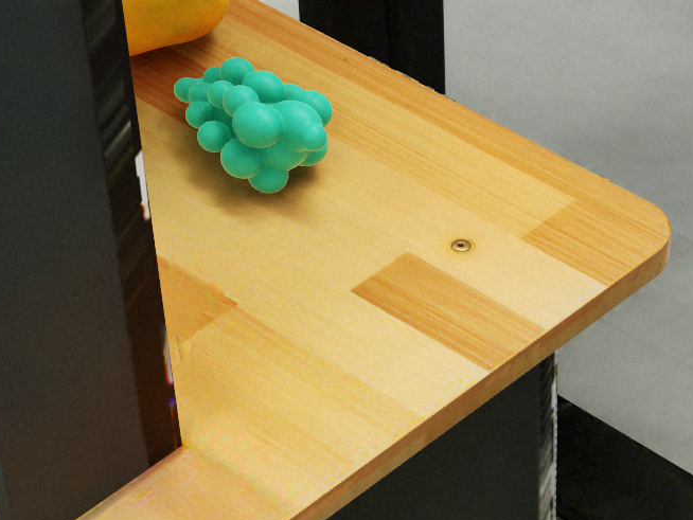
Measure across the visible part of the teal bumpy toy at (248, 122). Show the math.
Actual span ≈ 4.0 cm
Opposite edges: (226, 171), (271, 73)
Span in the image = sqrt((271 - 226)^2 + (171 - 73)^2) = 108 px
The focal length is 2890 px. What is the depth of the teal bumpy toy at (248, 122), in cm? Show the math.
Distance from the camera = focal length * actual span / span in the image = 2890 * 4.0 / 108 = 107.0 cm
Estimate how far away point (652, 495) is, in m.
1.696
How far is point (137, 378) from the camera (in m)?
0.914
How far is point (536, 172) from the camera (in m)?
1.049
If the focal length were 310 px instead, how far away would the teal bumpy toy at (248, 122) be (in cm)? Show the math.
Distance from the camera = focal length * actual span / span in the image = 310 * 4.0 / 108 = 11.5 cm
